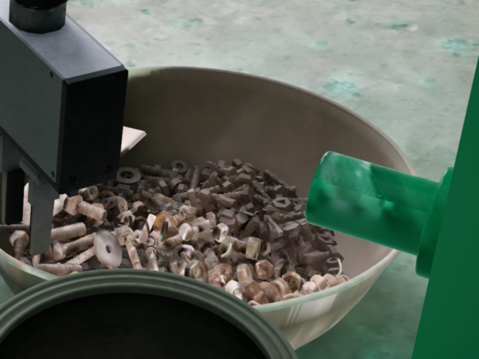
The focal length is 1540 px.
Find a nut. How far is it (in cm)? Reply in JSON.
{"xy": [221, 233], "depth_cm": 114.9}
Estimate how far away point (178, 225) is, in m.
1.21
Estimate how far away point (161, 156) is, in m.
1.28
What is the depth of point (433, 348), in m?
0.69
